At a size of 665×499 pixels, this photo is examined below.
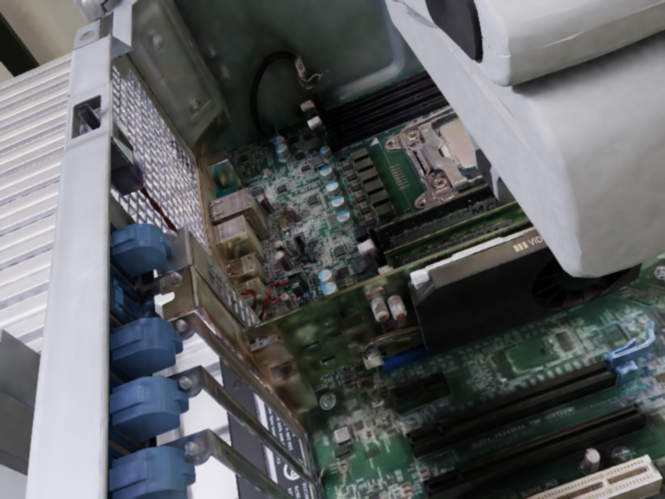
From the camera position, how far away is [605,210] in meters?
0.156

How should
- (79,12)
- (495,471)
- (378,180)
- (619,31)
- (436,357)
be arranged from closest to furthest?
(619,31)
(495,471)
(436,357)
(378,180)
(79,12)

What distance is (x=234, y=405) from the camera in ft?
0.605

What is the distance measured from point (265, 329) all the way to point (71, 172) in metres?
0.089

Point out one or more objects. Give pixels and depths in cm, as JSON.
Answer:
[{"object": "graphics card", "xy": [486, 268], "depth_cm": 20.6}]

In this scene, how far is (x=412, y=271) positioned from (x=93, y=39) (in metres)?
0.182

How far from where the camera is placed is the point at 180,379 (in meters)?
0.166

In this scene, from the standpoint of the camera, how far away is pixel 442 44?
0.225 metres

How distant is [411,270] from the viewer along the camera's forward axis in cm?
21.7

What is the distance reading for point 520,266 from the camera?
8.25 inches

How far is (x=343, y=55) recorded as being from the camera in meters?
0.386

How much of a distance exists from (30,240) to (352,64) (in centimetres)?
28.2

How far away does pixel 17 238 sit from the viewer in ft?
1.489

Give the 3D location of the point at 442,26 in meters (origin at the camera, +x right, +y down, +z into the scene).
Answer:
(0.030, -0.060, 0.155)

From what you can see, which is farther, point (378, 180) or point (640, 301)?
point (378, 180)

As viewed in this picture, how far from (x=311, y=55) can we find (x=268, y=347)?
23.1 cm

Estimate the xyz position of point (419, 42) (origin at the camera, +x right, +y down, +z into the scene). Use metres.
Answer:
(0.040, -0.094, 0.261)
